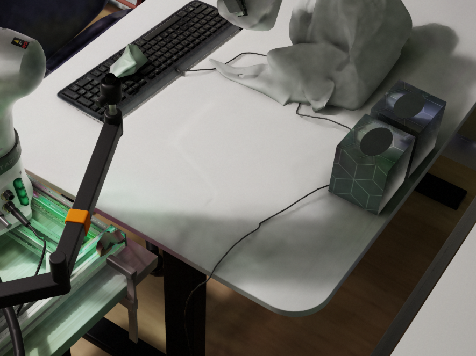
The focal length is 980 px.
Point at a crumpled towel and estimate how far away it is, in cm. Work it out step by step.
Location: (338, 46)
Edge pixels: (292, 12), (364, 102)
Span in pixels = √((364 − 292)² + (102 − 12)²) = 115 px
Real span ≈ 24.9 cm
Distance from the camera = focal length × real span / span in pixels = 980 × 24.9 / 115 = 212.2 cm
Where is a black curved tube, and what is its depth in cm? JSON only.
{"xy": [16, 343], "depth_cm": 156.2}
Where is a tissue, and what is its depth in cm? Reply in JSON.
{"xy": [264, 17], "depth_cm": 196.5}
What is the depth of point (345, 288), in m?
2.654
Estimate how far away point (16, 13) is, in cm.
237.8
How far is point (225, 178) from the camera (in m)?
1.939
